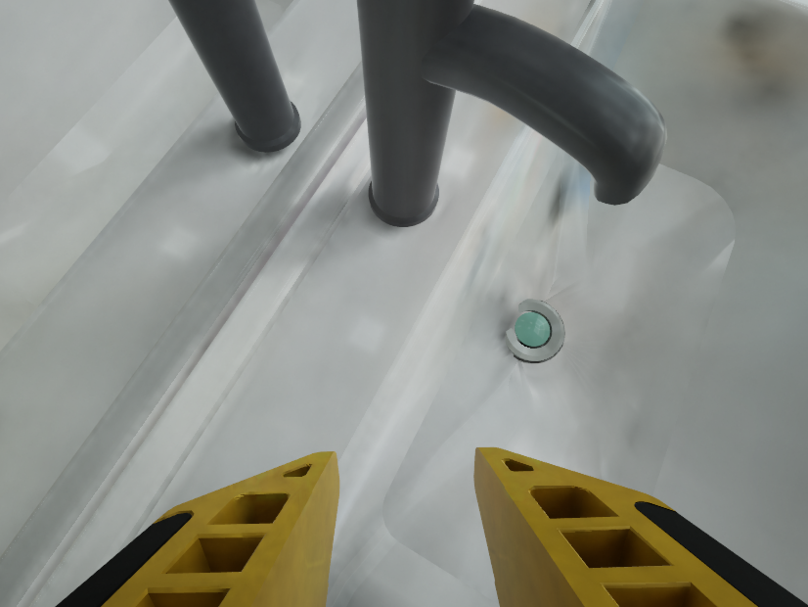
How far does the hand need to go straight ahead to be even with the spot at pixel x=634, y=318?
23.5 cm.
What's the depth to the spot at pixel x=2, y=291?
32.3 cm.
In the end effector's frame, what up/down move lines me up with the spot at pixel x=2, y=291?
3.5 cm down.
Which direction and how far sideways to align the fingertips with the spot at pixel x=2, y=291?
36.3 cm left.
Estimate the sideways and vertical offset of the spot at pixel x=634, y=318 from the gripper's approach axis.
22.8 cm right, 6.2 cm down.
